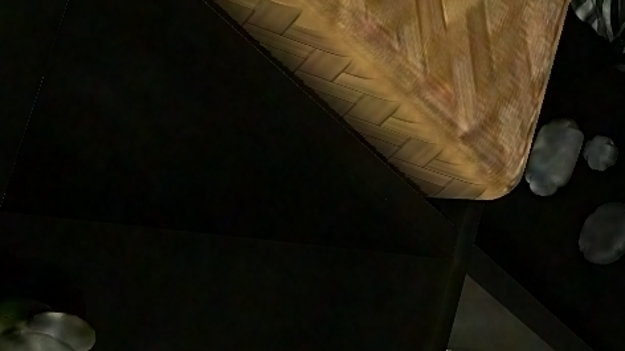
Quick question, how long is the long pebble near (550, 152)? Approximately 5 cm.
Find the distance between the flat grey pebble near (600, 227) and the long pebble near (550, 152). Approximately 7 cm.
Before I do anything, I need to know how wide the long pebble near (550, 152) is. Approximately 3 cm.
From this vantage point, how far off is the small pebble near (601, 152)? Approximately 156 cm.
